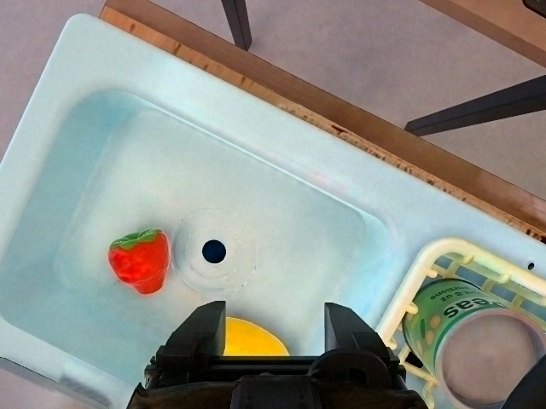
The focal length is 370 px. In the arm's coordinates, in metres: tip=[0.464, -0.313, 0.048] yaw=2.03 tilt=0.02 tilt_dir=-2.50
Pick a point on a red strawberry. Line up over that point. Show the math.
Red strawberry: at (129, 253)
Going straight down, the gripper lands at: (275, 273)
Gap right in the image: about -0.094 m
Gap up in the image: about 0.025 m
Image right, in the arm's axes = (cos(yaw), sin(yaw)) = (cos(2.03), sin(2.03)) = (-0.443, 0.896)
Image up, in the arm's axes = (-sin(yaw), cos(yaw)) = (-0.896, -0.443)
Move = gap right * image right + gap up * image up = -0.094 * (-0.443, 0.896) + 0.025 * (-0.896, -0.443) = (0.019, -0.095) m
New position = tip + move = (0.464, -0.313) + (0.019, -0.095) = (0.483, -0.408) m
Distance to move = sqrt(0.019^2 + (-0.095)^2) = 0.097 m
Lined up already (within 0.02 m)? 0.097 >= 0.02, so no
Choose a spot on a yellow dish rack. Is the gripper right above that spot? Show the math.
Yellow dish rack: at (399, 305)
Going straight down, the gripper lands at: (275, 273)
Gap right in the image: about 0.071 m
Gap up in the image: about 0.001 m
Image right, in the arm's axes = (cos(yaw), sin(yaw)) = (cos(2.03), sin(2.03)) = (-0.443, 0.896)
Image up, in the arm's axes = (-sin(yaw), cos(yaw)) = (-0.896, -0.443)
Move = gap right * image right + gap up * image up = 0.071 * (-0.443, 0.896) + 0.001 * (-0.896, -0.443) = (-0.032, 0.063) m
New position = tip + move = (0.464, -0.313) + (-0.032, 0.063) = (0.432, -0.250) m
Distance to move = sqrt((-0.032)^2 + 0.063^2) = 0.071 m
Lined up (within 0.02 m)? 0.071 >= 0.02, so no
